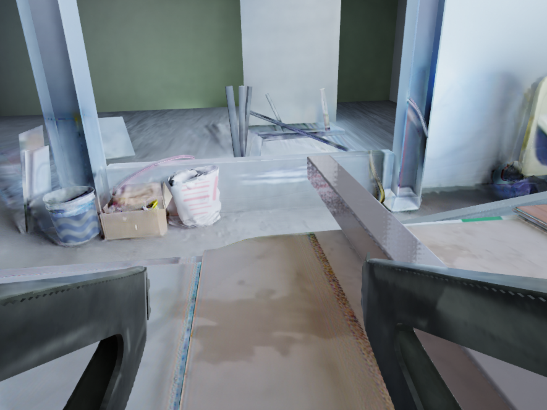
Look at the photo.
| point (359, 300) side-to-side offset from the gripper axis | Right by 120 millimeters. |
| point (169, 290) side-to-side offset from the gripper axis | Left by 102 millimeters. |
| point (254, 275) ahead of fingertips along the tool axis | 338 millimeters. |
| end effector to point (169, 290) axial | 321 millimeters. |
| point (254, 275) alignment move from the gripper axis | Right by 3 millimeters; down by 164 millimeters. |
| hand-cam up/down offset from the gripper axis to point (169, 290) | Down by 176 millimeters. |
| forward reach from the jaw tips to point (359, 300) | 282 millimeters. |
